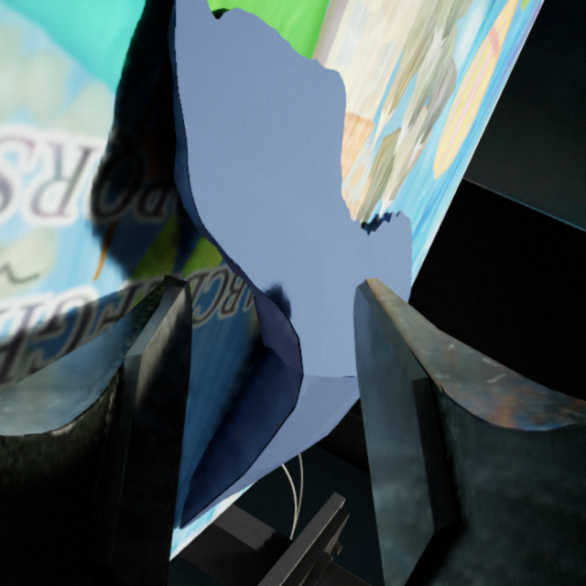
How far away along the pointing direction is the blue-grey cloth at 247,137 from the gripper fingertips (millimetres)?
Roughly 13 mm.
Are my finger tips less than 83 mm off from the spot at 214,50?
yes
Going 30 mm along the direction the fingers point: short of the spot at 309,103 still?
yes
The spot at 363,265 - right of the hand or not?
yes
